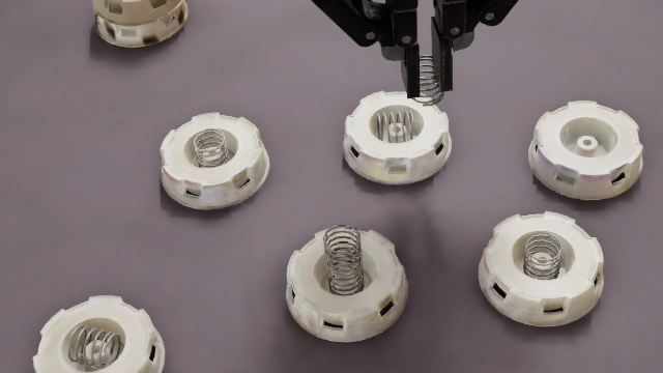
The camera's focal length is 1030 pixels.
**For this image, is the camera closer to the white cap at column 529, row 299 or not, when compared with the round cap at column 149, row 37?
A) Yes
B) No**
A

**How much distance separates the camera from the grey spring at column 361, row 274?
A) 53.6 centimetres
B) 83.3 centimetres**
A

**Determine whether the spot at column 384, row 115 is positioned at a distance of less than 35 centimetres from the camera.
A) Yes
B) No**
B

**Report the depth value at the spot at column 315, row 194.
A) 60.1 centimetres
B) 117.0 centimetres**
A

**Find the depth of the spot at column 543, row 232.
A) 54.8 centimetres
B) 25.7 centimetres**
A

